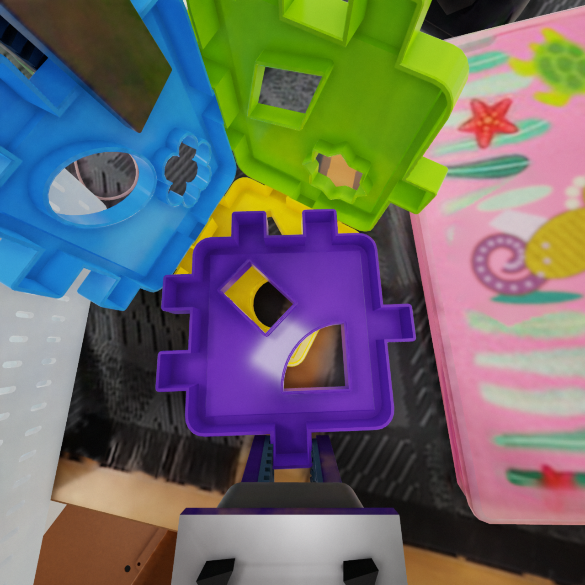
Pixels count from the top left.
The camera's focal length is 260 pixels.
- dist the purple plastic toy at x=223, y=387 to pixel x=312, y=200, in centimetres? Return JSON.
- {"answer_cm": 13.2}
- Where along the depth axis is the purple plastic toy at x=223, y=387, counting from the camera, in centimetres? Return JSON.
- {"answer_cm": 12.7}
- Next: depth of pixel x=176, y=382 minus depth of pixel x=335, y=27. In centimetres, please. Return JSON.
- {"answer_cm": 5.5}
- Find the distance between pixel x=312, y=200 and the camera. In centimetres, please. Return JSON.
- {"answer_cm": 18.0}
- Camera-to-pixel x=321, y=36 range, in centimetres? Return JSON.
- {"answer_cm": 7.4}
- Camera-to-pixel x=502, y=394 range, in centimetres? Return JSON.
- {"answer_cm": 13.1}
- Say the depth of pixel x=497, y=384. In centimetres, please. Return JSON.
- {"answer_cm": 13.2}
- the camera and pixel x=502, y=288 more than 30 cm apart? Return JSON.
- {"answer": false}
